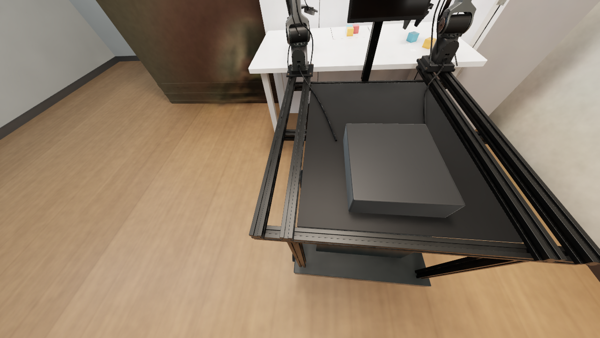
**Which is at a greater distance from the camera, point (130, 193) or point (379, 8)?**
point (130, 193)

**Along the viewing direction, how far away is point (133, 17), in metres?**
1.497 m

**What is the depth separation between point (504, 226) and point (412, 29), the farther of the two, in metres?**
0.742 m

**If I'm looking through this camera, how far away is point (459, 80), in metres?**
1.083 m

**Estimate, in the real 3D scene, the distance from point (379, 8) to point (504, 226). Answer in metres.**
0.708 m

**If I'm looking through this camera, how far away is point (200, 242), in metres?**
1.169 m

